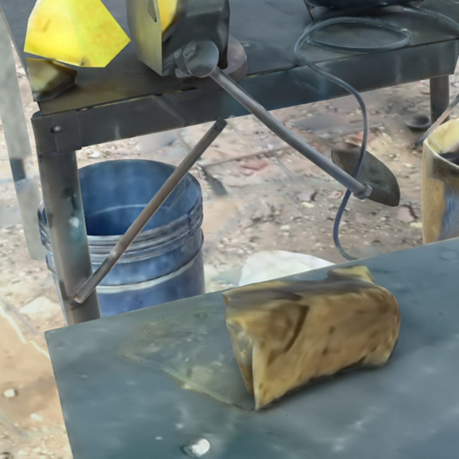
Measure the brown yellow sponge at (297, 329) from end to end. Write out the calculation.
Actual size ≈ 12.7 cm
Edge pixels: (234, 352), (393, 295)
Size in the image = √((393 − 234)² + (352 − 295)²) = 169 px
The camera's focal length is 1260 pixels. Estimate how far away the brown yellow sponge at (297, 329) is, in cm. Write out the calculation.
Depth = focal length × actual size ÷ size in the image = 1260 × 12.7 ÷ 169 = 94.7 cm
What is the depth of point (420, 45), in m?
1.59
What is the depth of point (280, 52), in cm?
161.0
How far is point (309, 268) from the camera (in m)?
2.09
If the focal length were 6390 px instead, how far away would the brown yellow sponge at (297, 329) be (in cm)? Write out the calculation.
Depth = focal length × actual size ÷ size in the image = 6390 × 12.7 ÷ 169 = 480.2 cm
